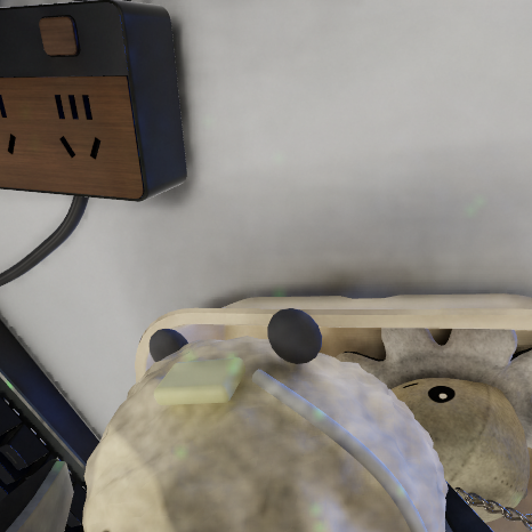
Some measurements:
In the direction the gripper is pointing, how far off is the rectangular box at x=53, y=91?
12 cm.

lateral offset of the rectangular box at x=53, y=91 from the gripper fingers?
7 cm to the left.

